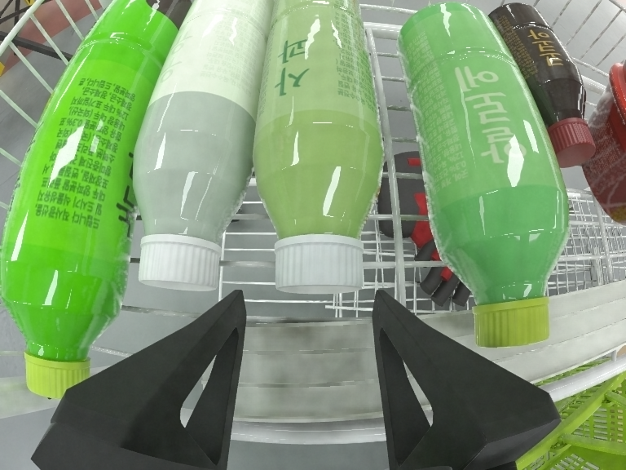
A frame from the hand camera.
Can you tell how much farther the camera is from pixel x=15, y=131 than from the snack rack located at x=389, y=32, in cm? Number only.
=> 44.5
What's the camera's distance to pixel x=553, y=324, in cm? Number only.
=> 11.9
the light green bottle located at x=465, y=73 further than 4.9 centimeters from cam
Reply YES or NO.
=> YES
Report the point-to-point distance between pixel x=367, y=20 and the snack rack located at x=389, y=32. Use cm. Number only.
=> 69.4
